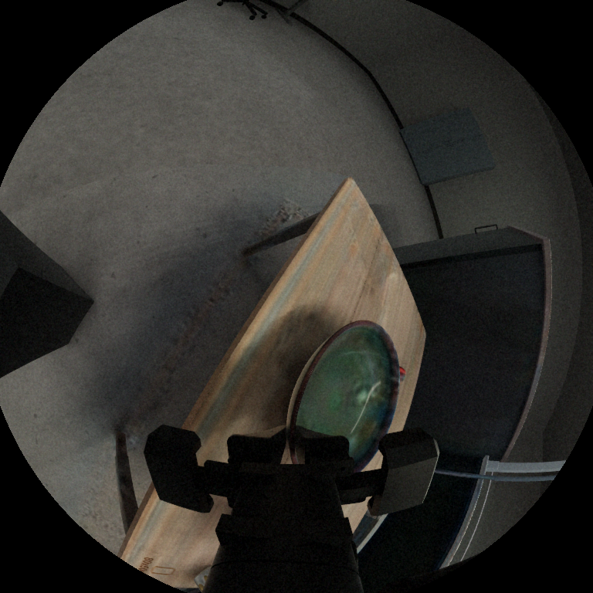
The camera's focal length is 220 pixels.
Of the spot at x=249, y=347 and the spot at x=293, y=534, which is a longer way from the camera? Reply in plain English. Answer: Looks like the spot at x=249, y=347.
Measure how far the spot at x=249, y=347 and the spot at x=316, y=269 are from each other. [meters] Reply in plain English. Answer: I get 0.139 m.
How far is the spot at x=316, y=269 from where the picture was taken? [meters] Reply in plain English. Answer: The depth is 0.290 m.
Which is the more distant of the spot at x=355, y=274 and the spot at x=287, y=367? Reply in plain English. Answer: The spot at x=355, y=274 sits farther back.
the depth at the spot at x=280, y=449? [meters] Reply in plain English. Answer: Estimated at 0.143 m.
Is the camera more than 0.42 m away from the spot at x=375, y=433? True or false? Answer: False
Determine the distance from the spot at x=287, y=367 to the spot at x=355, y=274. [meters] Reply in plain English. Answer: Straight line: 0.200 m.
